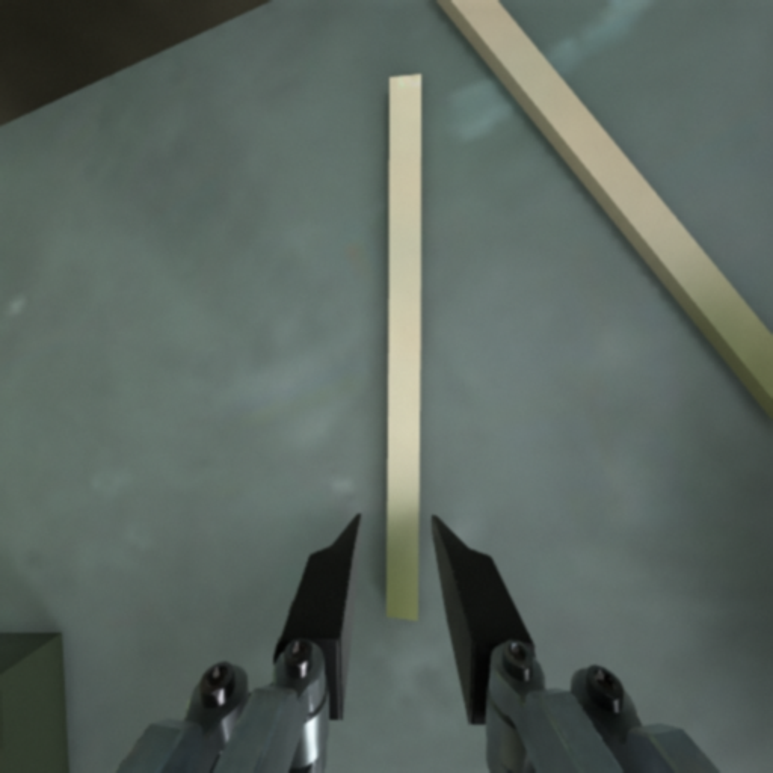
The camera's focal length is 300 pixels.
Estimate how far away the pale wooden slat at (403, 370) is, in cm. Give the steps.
Actual size ≈ 24.7 cm
Endpoints: (402, 618), (406, 75)
Apparent size = √((406 - 402)² + (618 - 75)²) = 543 px
Distance from the camera = focal length × actual size / apparent size = 300 × 24.7 / 543 = 13.6 cm
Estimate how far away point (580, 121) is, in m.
0.129
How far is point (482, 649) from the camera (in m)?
0.062
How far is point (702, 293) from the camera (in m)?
0.123
